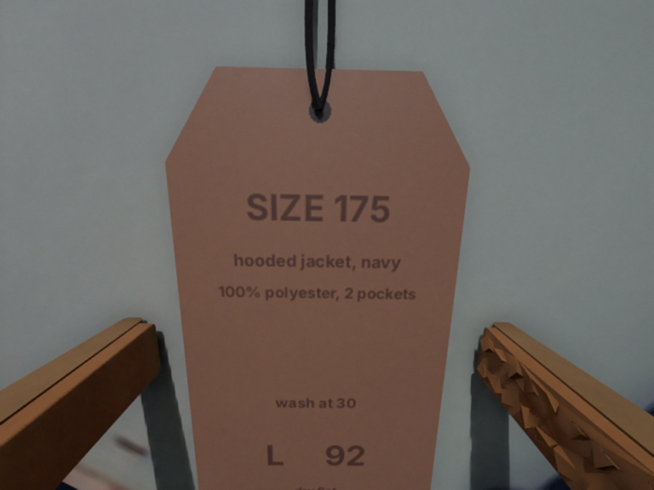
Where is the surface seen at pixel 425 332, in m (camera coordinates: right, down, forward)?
(0.022, 0.020, 0.061)

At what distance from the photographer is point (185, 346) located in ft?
0.202

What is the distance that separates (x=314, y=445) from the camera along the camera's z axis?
0.222 ft

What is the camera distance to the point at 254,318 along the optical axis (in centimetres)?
6.0

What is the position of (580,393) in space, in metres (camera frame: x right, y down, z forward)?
(0.038, 0.022, 0.041)

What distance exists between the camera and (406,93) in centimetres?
5.1

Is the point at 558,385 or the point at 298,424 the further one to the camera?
the point at 298,424

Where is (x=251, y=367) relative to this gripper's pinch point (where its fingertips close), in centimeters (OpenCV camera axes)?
(-1.5, 0.5, 0.1)

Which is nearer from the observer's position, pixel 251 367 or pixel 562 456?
pixel 562 456

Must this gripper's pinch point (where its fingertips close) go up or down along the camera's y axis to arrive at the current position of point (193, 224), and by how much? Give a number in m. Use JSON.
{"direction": "up", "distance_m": 0.028}

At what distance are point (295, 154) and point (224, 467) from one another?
0.078m

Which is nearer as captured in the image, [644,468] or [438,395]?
[644,468]

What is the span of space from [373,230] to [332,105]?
0.083ft

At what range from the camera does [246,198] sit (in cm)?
5.5

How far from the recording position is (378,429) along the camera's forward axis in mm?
67

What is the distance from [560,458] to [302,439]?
2.02 inches

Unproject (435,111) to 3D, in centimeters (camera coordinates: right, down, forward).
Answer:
(2.1, -2.5, 5.2)

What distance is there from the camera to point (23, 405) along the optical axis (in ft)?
0.120

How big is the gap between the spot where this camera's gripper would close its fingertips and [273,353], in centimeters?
1.0

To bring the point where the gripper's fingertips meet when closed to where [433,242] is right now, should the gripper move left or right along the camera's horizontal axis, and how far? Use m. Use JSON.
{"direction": "right", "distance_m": 0.024}

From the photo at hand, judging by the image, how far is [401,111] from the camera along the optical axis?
0.170 feet

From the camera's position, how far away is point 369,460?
0.069m

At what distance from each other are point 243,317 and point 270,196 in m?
0.027

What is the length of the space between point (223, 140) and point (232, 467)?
78 millimetres
